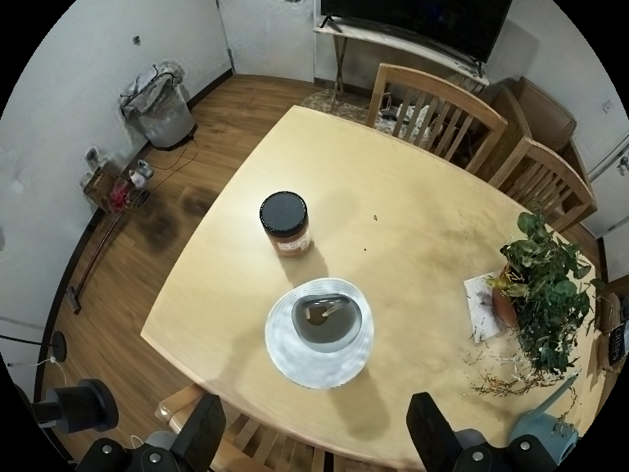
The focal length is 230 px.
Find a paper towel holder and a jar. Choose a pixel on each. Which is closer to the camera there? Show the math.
Paper towel holder: pixel (341, 301), depth ≈ 14.4 cm
Jar: pixel (292, 245), depth ≈ 38.0 cm
Comparison: 14.4 < 38.0
Closer: paper towel holder
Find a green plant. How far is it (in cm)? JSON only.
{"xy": [541, 276], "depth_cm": 26.5}
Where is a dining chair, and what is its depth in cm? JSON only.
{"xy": [500, 126], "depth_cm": 52.1}
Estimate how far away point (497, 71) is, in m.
0.965
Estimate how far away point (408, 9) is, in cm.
77.6
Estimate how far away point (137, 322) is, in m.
1.051
